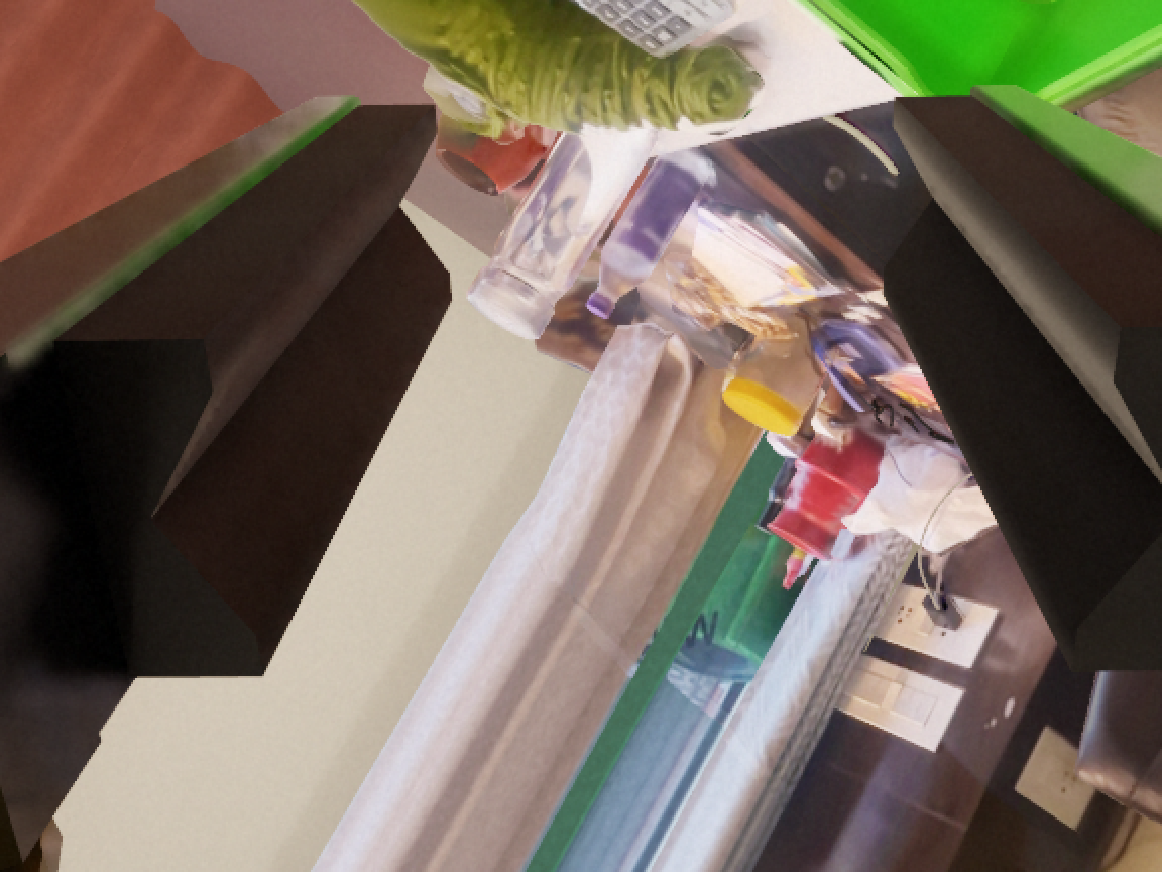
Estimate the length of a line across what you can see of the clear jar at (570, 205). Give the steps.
True size ~ 8.4 cm
Edge pixels: (532, 182), (607, 227)
Apparent size = sqrt((607 - 532)**2 + (227 - 182)**2) = 87 px
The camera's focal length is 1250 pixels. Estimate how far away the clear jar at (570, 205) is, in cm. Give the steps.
Depth = focal length * true size / apparent size = 1250 * 8.4 / 87 = 120.7 cm
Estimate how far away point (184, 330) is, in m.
0.063
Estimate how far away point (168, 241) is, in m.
0.076
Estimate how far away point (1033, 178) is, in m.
0.089
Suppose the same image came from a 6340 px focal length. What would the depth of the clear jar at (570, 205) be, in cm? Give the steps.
Depth = focal length * true size / apparent size = 6340 * 8.4 / 87 = 612.1 cm
